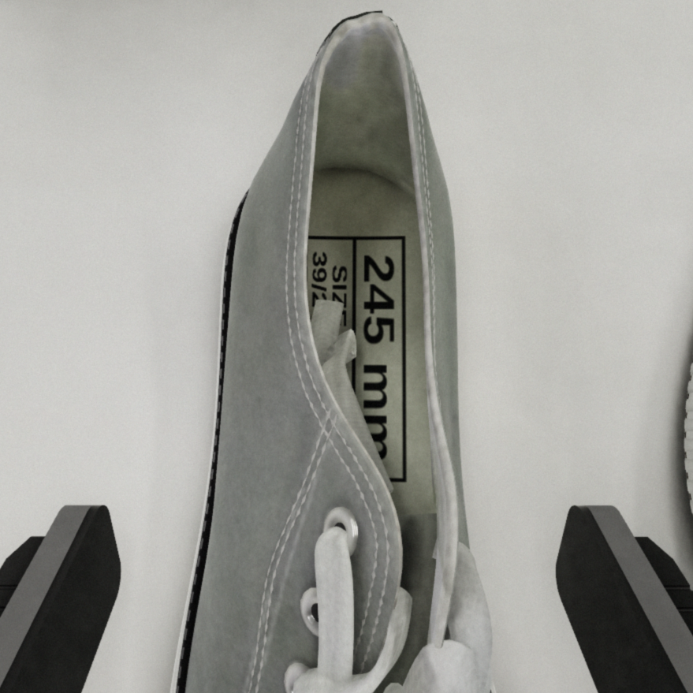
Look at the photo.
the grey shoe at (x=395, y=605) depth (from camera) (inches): 4
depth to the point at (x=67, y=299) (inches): 7
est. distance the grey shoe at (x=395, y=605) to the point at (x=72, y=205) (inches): 6
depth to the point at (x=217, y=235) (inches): 8
